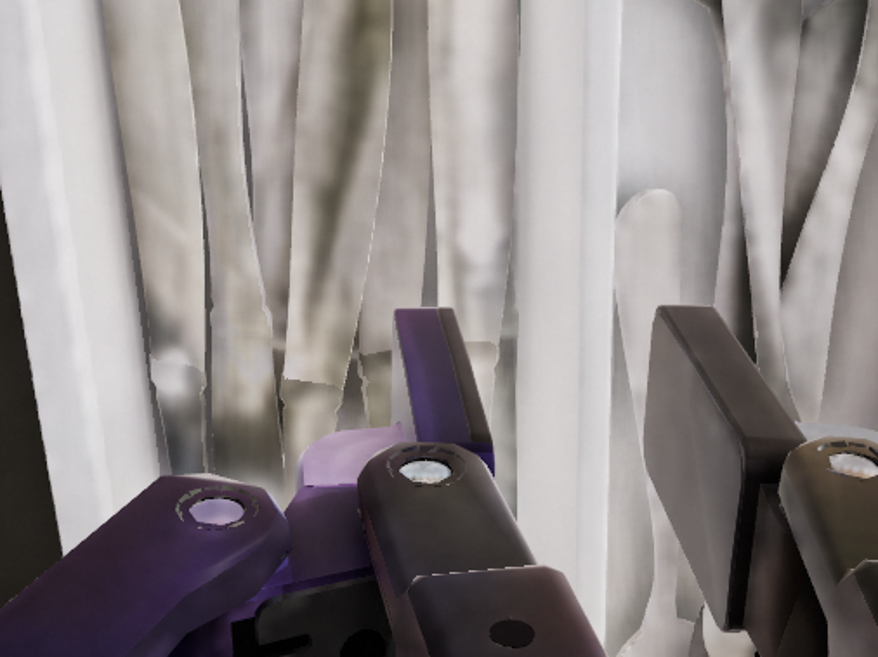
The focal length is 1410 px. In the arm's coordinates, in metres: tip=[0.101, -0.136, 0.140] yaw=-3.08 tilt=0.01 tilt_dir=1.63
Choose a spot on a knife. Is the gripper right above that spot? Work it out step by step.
Knife: pixel (353, 4)
Where the gripper would land: (455, 134)
Gap right in the picture: about -0.019 m
Gap up in the picture: about 0.026 m
Picture right, in the arm's axes = (cos(yaw), sin(yaw)) = (cos(-3.08), sin(-3.08)) = (-0.998, -0.062)
Picture up, in the arm's axes = (-sin(yaw), cos(yaw)) = (0.062, -0.998)
Move = gap right * picture right + gap up * picture up = -0.019 * (-0.998, -0.062) + 0.026 * (0.062, -0.998) = (0.021, -0.025) m
Goal = tip + move = (0.101, -0.136) + (0.021, -0.025) = (0.122, -0.161) m
Distance to move = sqrt(0.021^2 + (-0.025)^2) = 0.033 m
Lined up (within 0.02 m)? 0.033 >= 0.02, so no
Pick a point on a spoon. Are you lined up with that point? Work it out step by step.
Spoon: pixel (766, 51)
Where the gripper would land: (455, 134)
Gap right in the picture: about 0.056 m
Gap up in the picture: about 0.017 m
Picture right, in the arm's axes = (cos(yaw), sin(yaw)) = (cos(-3.08), sin(-3.08)) = (-0.998, -0.062)
Picture up, in the arm's axes = (-sin(yaw), cos(yaw)) = (0.062, -0.998)
Move = gap right * picture right + gap up * picture up = 0.056 * (-0.998, -0.062) + 0.017 * (0.062, -0.998) = (-0.055, -0.020) m
Goal = tip + move = (0.101, -0.136) + (-0.055, -0.020) = (0.046, -0.156) m
Distance to move = sqrt((-0.055)^2 + (-0.020)^2) = 0.059 m
Lined up (within 0.02 m)? 0.059 >= 0.02, so no
